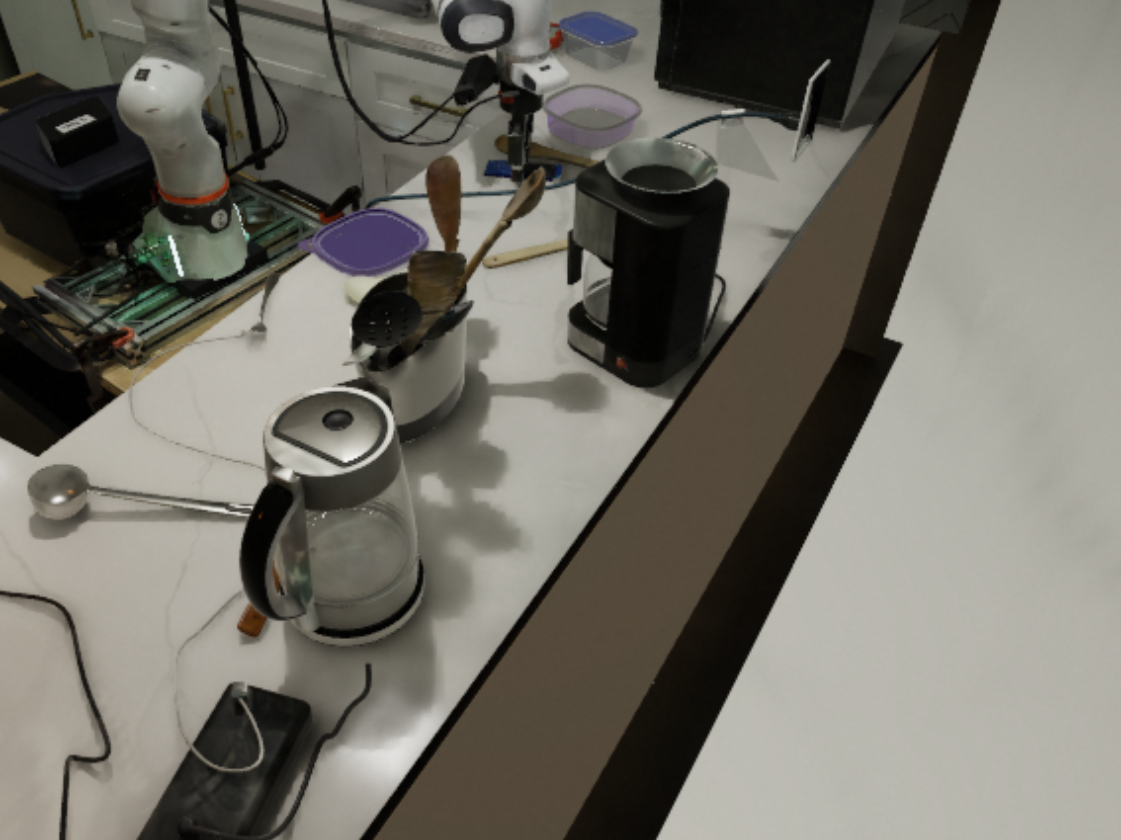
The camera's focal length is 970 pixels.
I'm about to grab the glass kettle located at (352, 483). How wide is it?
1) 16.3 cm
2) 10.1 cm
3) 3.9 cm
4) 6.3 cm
1
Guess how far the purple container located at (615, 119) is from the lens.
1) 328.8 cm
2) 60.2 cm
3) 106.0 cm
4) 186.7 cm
4
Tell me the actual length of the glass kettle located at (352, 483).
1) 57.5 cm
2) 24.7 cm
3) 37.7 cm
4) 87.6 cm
2
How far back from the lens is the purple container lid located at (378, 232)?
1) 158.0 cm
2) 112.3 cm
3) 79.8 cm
1
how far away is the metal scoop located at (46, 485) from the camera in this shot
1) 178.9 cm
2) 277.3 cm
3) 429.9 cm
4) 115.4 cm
4
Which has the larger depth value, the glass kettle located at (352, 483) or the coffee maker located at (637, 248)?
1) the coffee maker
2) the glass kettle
1
